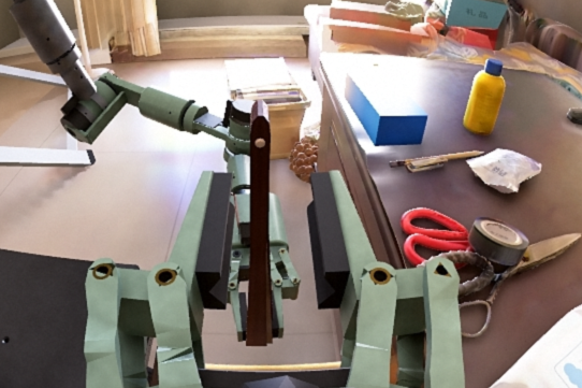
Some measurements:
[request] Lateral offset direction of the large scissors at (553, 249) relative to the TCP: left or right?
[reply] right
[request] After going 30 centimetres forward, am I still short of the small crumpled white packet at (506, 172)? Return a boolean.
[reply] false
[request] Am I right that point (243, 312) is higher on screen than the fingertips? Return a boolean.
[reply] false
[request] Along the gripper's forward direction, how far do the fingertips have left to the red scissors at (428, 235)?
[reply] 12.3 centimetres
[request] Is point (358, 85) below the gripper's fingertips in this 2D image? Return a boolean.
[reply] false
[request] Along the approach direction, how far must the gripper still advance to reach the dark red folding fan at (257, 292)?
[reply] 5.5 centimetres
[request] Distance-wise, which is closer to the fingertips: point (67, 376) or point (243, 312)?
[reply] point (243, 312)
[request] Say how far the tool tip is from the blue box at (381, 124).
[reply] 37.7 centimetres
